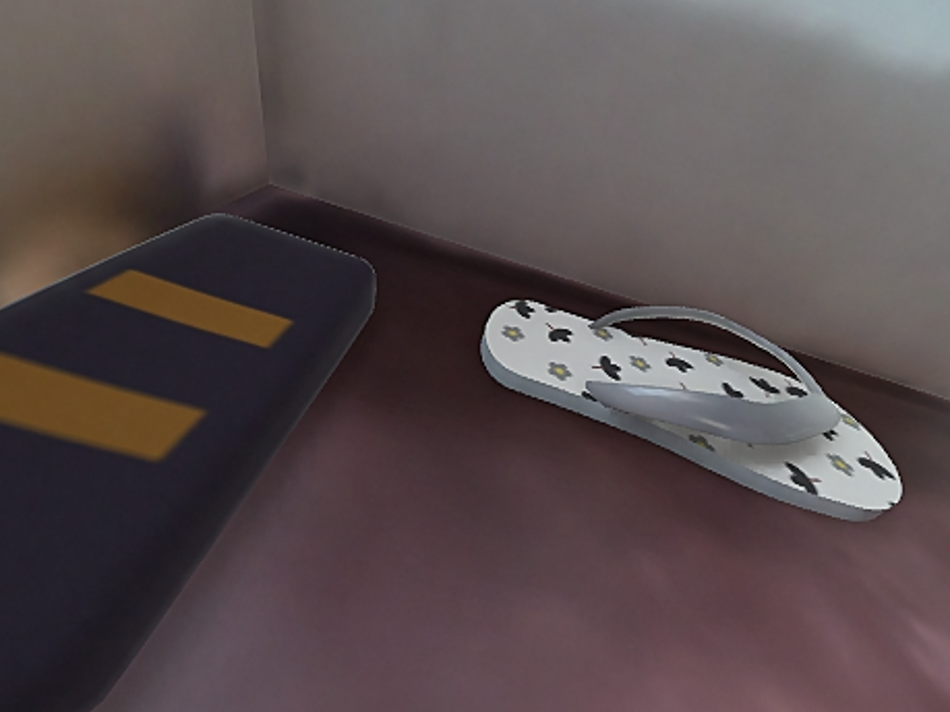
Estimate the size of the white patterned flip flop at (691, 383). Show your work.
Real span ≈ 24.1 cm
Edge pixels: (501, 304), (896, 469)
Span in pixels = √((896 - 501)² + (469 - 304)²) = 428 px
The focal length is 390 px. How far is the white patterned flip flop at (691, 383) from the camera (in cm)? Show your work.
Depth = focal length × real span / span in pixels = 390 × 24.1 / 428 = 22.0 cm
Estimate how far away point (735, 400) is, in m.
0.18
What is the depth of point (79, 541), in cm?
8.0
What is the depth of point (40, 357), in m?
0.10
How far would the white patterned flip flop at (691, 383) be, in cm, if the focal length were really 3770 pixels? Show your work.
Depth = focal length × real span / span in pixels = 3770 × 24.1 / 428 = 212.3 cm
